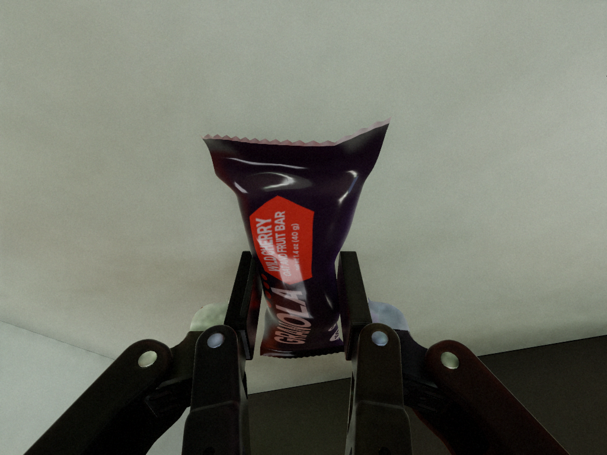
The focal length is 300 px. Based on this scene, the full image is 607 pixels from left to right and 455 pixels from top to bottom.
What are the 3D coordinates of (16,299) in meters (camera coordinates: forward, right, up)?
(0.271, -0.261, -0.065)

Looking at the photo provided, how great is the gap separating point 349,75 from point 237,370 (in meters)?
0.12

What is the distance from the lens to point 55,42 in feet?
0.39

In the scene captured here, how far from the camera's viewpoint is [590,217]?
0.18 metres

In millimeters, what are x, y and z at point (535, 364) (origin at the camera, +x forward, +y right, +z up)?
(314, 244, -145)

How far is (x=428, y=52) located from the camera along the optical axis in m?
0.12

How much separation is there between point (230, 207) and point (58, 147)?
3.58 inches

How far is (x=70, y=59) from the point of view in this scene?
0.12 m

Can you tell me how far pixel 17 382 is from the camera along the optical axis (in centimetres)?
29.7

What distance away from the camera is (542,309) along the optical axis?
0.26 meters

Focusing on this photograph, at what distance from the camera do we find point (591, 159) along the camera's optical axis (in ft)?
0.50

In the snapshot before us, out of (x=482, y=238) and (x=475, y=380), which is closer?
(x=475, y=380)

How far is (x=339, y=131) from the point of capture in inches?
5.64

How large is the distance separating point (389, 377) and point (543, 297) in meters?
0.25

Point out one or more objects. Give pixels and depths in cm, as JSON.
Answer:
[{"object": "purple snack bar", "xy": [299, 272], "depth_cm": 10.8}]

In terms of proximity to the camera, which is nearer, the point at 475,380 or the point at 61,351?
the point at 475,380

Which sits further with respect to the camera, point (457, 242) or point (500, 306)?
point (500, 306)
